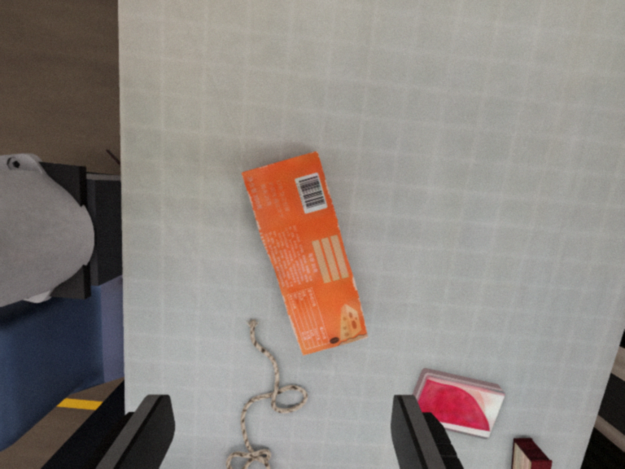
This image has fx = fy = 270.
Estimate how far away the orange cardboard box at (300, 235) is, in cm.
31.3
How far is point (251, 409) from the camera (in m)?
0.398
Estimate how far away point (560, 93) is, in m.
0.330
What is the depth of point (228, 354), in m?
0.381
